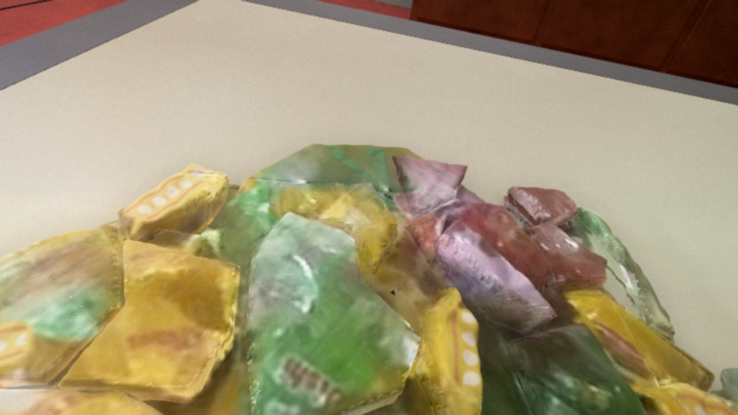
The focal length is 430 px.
Operator: What is the Euclidean distance between the purple wrapped sweet at pixel 488,270 and the yellow wrapped sweet at pixel 166,348?
Robot: 6.9 centimetres
Operator: How far away from the viewer does the yellow wrapped sweet at pixel 166,348 sit?
Robot: 7.1 centimetres
Operator: How far into the scene is the purple wrapped sweet at pixel 488,270, counting from the camera?
Robot: 10.0 centimetres
Operator: So is the green wrapped sweet at pixel 287,167 further from the camera than 30 centimetres, would you say? (yes/no)
Robot: no
Operator: What distance separates the surface at 333,350 from the camera?
Robot: 7.4 centimetres
Operator: What's the z-distance of the surface at 545,368 from the camera?
Robot: 9.2 centimetres
Operator: Estimate the camera's range to the surface at 558,295.
Robot: 11.6 centimetres
Operator: distance from camera to the surface at 517,382?
Robot: 9.2 centimetres
